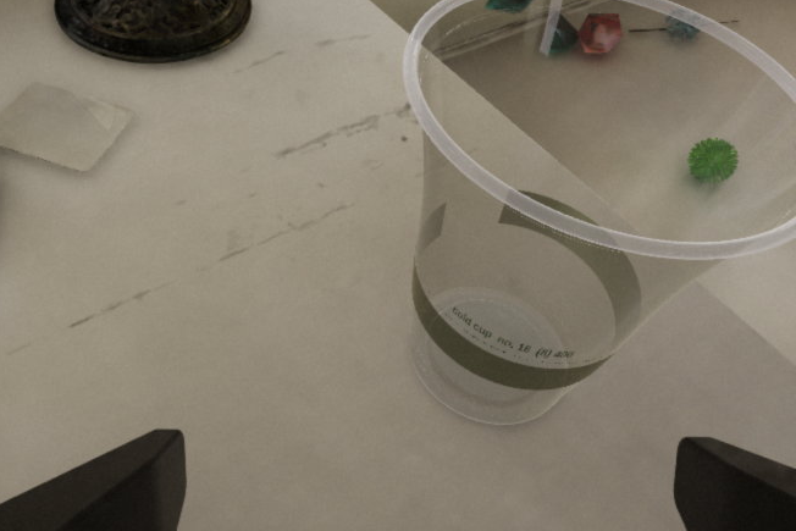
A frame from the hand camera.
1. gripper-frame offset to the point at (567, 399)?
Move the gripper 5.7cm right, 4.2cm down and 12.3cm forward.
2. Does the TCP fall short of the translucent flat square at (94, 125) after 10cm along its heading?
Yes.
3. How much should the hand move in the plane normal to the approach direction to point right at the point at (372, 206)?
It's 0.5cm left and 1.1cm up.
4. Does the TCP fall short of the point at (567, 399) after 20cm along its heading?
No.
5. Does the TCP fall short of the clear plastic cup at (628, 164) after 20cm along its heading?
No.
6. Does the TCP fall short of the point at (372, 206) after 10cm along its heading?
Yes.
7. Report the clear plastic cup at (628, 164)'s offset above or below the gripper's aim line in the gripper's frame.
It's 3.4cm up.
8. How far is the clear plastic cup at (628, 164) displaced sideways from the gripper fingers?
I'd say 6.7cm right.
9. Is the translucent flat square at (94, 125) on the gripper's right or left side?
Going by the photo, left.
